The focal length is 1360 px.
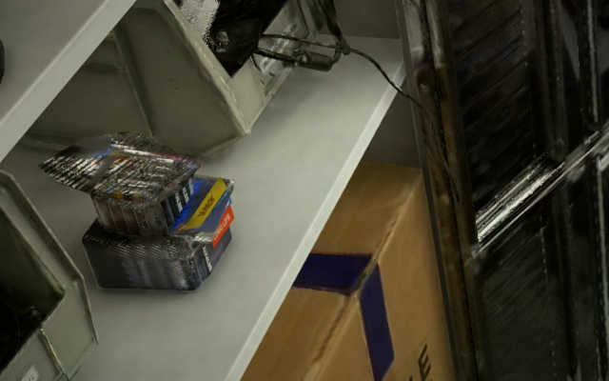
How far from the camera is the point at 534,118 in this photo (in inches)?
54.79

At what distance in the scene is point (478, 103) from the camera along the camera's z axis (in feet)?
4.300

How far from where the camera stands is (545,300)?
1.544 m

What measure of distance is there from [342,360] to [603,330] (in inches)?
23.60

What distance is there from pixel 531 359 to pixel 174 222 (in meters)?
0.660

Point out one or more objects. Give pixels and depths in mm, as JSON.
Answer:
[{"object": "power supplies", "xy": [299, 58], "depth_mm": 1141}, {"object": "battery pack", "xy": [182, 225], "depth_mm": 1038}]

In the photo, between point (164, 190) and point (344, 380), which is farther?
point (344, 380)

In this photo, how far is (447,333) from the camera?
1441mm

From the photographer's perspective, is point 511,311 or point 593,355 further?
point 593,355

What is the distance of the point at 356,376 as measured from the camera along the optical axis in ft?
3.968

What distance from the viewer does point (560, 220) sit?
150.3 cm

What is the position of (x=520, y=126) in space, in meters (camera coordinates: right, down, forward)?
(0.219, -0.065, 1.379)

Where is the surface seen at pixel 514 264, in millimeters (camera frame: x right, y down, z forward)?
(226, 79, 1465)

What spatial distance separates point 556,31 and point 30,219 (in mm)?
626

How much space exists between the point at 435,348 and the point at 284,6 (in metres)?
0.417

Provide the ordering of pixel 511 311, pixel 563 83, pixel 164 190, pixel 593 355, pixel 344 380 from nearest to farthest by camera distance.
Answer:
pixel 164 190
pixel 344 380
pixel 563 83
pixel 511 311
pixel 593 355

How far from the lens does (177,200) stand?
103.8 cm

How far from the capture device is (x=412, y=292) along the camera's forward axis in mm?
1321
